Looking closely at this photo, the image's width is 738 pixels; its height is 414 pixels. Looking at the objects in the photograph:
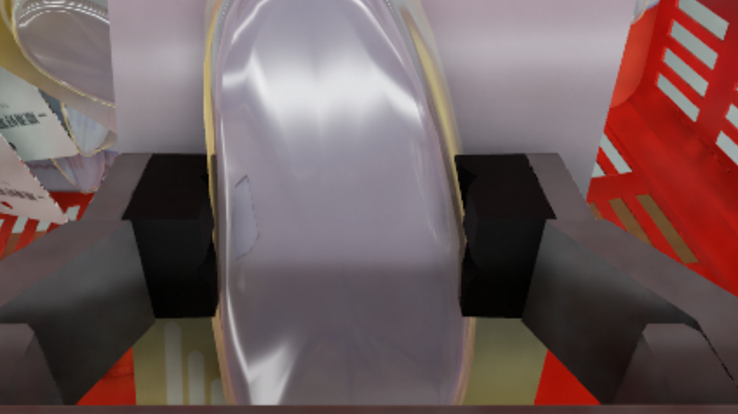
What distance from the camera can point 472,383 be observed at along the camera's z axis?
113 millimetres

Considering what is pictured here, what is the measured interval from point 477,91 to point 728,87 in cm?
22.3

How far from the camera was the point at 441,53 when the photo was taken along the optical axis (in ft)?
0.28

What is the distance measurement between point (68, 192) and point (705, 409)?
32.7 centimetres

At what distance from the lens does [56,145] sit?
260 mm

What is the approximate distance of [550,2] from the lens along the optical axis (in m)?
0.08

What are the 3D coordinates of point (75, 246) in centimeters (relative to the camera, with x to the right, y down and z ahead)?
(-3.3, 0.4, 6.7)

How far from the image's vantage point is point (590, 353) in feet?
0.25

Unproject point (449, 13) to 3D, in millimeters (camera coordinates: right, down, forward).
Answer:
(11, -27, 81)

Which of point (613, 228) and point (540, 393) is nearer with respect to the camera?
point (613, 228)

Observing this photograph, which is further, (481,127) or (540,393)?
(540,393)

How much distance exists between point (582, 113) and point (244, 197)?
0.05 meters

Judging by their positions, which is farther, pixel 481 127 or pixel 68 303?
pixel 481 127

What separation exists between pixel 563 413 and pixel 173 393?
0.280 feet

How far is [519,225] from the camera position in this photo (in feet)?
0.24

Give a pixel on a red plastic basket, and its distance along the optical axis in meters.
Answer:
(697, 174), 0.288 meters

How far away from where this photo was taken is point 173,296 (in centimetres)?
8.0

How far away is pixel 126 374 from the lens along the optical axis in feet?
0.84
